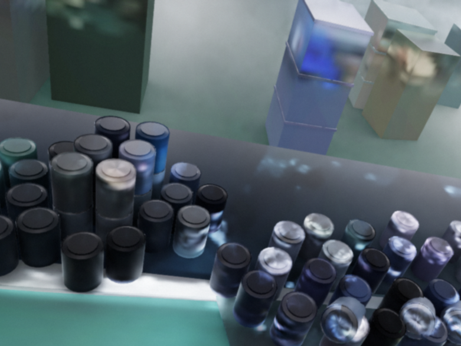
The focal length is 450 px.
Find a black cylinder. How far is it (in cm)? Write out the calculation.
Location: (74, 257)
Endpoints: (82, 231), (82, 292)
Span in pixels = 292 - 231 = 61 px
Real span: about 9.9 cm
Distance from the camera = focal length * real span / span in pixels = 450 * 9.9 / 61 = 73.0 cm
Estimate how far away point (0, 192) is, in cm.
78.3
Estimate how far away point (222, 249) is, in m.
0.764
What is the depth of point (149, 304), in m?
0.750
